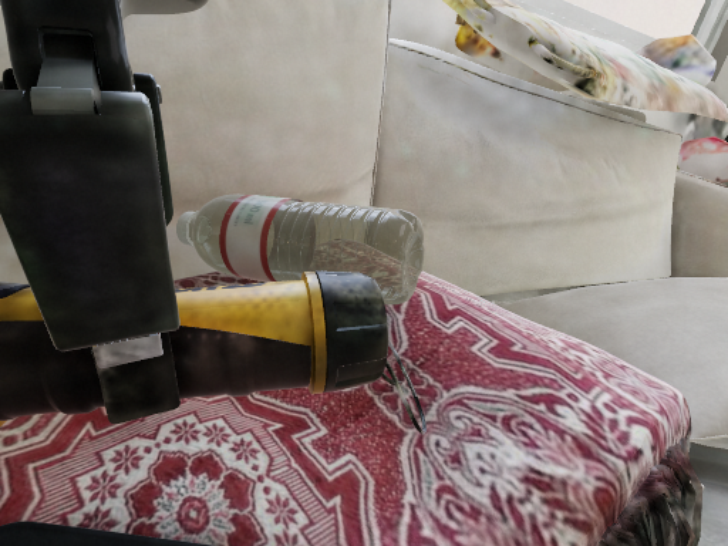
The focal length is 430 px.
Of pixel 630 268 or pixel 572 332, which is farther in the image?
pixel 630 268

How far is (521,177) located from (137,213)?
27.06 inches

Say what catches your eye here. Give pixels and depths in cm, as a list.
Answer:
- floral blanket (538, 54): 53.6 cm

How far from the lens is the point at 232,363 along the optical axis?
0.15 m

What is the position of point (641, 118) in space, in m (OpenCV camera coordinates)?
(0.701, -0.389, 1.085)

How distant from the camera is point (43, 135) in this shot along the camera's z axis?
0.07m

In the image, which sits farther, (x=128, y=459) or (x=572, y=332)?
(x=572, y=332)

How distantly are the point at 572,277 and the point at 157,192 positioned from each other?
0.86m

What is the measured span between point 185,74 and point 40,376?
0.30m

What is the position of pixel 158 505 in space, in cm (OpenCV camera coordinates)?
(-8.3, 9.4, 17.4)

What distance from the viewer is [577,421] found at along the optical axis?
0.22 metres

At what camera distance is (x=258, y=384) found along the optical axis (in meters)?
0.16

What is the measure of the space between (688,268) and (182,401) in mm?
1155

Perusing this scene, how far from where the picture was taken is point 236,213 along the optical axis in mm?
310

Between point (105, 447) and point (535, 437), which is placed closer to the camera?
point (105, 447)

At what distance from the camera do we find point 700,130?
5.027ft

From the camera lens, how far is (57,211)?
8.0 centimetres

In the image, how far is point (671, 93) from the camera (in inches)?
30.14
